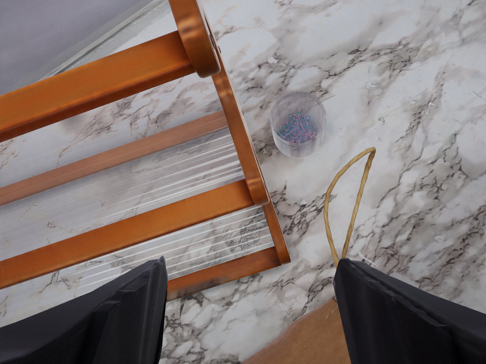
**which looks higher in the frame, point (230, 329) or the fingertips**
The fingertips.

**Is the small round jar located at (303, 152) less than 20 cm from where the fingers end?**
No.

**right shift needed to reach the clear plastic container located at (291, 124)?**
Yes.

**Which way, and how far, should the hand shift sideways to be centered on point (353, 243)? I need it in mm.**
Right: 117 mm.

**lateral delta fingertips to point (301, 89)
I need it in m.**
Right: 0.068 m.

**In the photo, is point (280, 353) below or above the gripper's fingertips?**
Below.

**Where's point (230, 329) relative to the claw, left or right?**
Left.

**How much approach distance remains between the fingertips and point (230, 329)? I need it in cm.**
14.6 cm.

